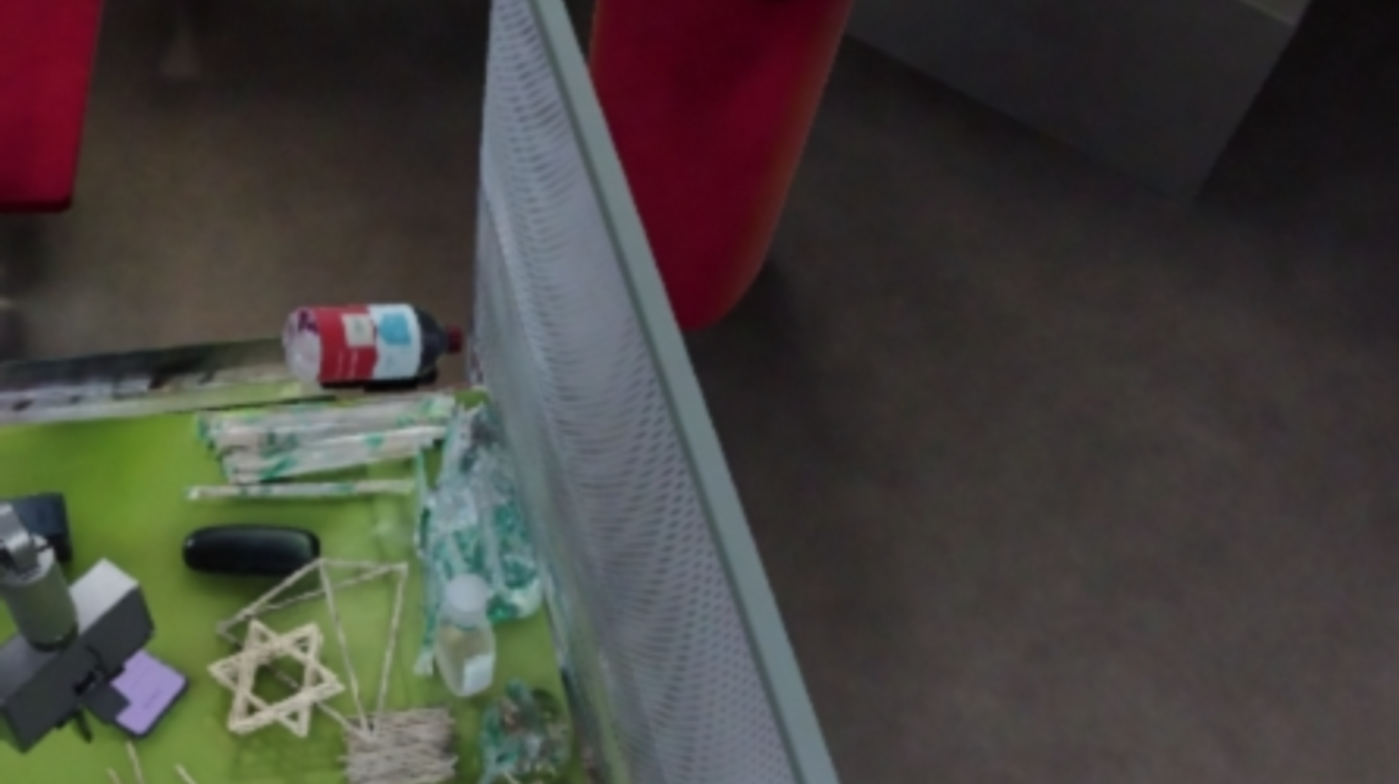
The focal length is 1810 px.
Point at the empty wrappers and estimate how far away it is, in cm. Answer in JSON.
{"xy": [481, 531], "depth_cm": 179.3}
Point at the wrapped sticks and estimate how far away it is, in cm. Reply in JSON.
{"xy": [243, 456], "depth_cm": 184.9}
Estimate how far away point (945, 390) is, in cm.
305.3
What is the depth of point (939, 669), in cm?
278.4
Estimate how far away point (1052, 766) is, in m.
2.739
